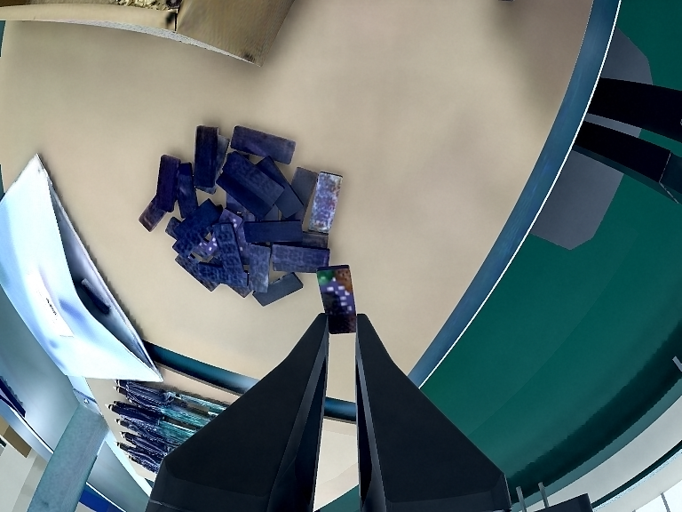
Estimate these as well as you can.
does the spot at 638,211 sit further than 400mm away from the lens
Answer: Yep
Out of the flat rectangular block at 339,289 and the dark rectangular block at 258,143, which one is the farther away?
Answer: The dark rectangular block is further.
The spot at 198,317 is how far from the camera?
Answer: Depth: 177mm.
distance from camera to the spot at 42,224?
Answer: Somewhere near 134mm.
Tell me the distance between the camera and the grey metal post at 76,454.
Answer: 222mm, roughly.
How far is the grey metal post at 76,454 located from the flat rectangular block at 339,289?
Answer: Close to 410mm.
